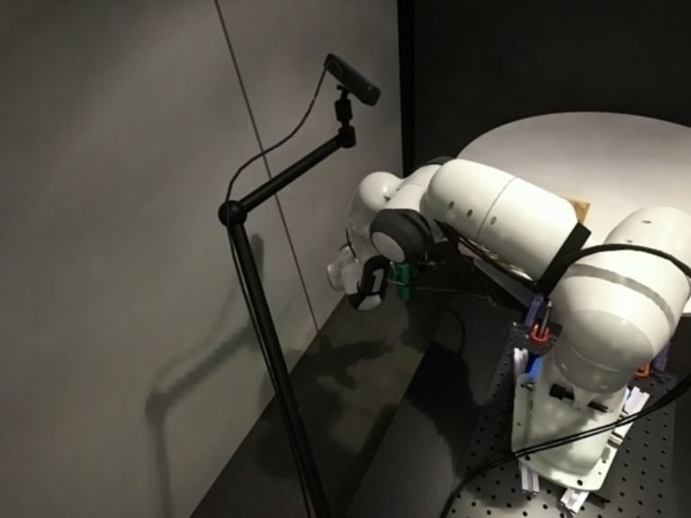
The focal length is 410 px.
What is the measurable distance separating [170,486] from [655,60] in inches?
88.64

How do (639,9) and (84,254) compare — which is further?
(639,9)

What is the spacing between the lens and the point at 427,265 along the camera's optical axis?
119.6 centimetres

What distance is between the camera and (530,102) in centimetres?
183.8

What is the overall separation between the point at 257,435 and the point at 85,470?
0.719 metres

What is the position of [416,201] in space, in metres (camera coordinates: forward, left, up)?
(0.654, -0.112, 0.091)

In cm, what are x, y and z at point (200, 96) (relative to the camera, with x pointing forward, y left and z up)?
(100.9, 35.6, 39.7)

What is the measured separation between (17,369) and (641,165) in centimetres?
181.8

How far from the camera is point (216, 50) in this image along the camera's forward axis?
101.2 centimetres

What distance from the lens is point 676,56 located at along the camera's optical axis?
1473mm

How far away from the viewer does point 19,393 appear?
83.4 cm

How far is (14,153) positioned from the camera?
0.713 meters

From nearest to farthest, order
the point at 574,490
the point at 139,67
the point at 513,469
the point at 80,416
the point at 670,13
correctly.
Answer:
the point at 574,490 → the point at 513,469 → the point at 139,67 → the point at 80,416 → the point at 670,13

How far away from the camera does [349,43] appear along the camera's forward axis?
4.929 feet

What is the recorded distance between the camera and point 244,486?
1534mm

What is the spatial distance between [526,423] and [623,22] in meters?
1.531

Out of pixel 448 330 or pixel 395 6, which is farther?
pixel 395 6

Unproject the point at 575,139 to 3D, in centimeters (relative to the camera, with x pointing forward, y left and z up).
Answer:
(153.0, -85.4, 44.3)

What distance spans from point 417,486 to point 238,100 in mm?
1011

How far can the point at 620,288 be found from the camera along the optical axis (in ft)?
1.503

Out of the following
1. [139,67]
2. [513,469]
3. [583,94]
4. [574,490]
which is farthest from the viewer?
[583,94]

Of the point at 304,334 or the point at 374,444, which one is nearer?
the point at 374,444

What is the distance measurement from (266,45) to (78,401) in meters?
1.029
